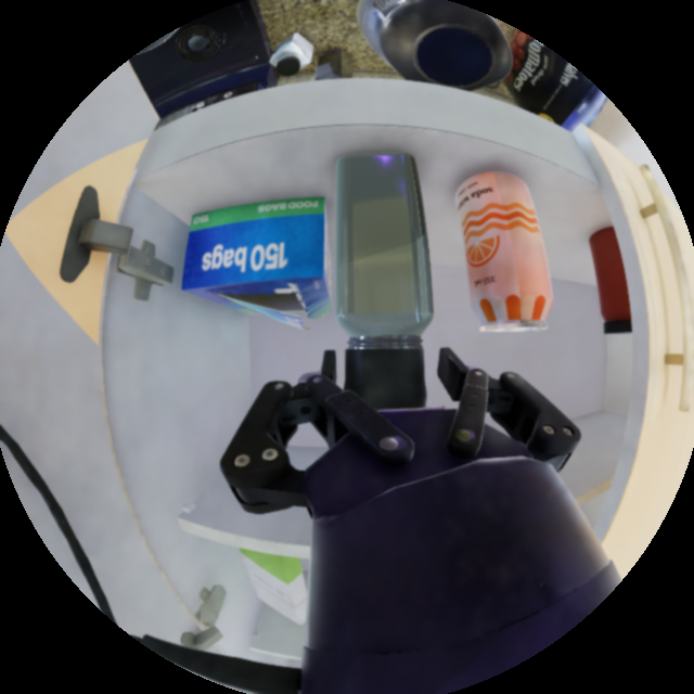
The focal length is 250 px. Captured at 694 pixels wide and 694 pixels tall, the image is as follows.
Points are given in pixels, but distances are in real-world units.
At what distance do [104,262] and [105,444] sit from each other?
0.392 ft

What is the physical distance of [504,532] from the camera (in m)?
0.024

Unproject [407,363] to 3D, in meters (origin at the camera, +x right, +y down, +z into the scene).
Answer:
(0.034, 0.009, 0.136)

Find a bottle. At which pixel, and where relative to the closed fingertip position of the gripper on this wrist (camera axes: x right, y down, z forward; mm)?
(367,281), offset (-17, -43, -41)

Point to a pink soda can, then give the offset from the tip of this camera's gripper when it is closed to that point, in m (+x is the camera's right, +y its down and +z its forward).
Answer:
[500, 245], offset (0.071, -0.073, -0.042)

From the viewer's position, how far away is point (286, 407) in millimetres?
113

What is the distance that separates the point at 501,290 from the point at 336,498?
5.74 inches

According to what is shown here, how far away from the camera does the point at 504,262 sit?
0.130m

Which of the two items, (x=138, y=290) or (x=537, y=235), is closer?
(x=537, y=235)

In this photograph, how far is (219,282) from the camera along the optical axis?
7.41 inches

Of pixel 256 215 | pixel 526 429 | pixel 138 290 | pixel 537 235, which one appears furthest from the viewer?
pixel 256 215

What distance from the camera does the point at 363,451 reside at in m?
0.078

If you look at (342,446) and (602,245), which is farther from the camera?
(602,245)

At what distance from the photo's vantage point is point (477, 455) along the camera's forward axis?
0.070 metres

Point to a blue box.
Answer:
(272, 255)

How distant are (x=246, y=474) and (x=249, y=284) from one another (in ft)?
0.547

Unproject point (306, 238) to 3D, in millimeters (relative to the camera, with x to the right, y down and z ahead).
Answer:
(-34, -90, 190)

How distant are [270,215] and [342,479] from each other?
0.208 meters

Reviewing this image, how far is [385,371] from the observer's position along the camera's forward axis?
0.134 meters

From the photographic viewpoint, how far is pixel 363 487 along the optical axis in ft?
0.209
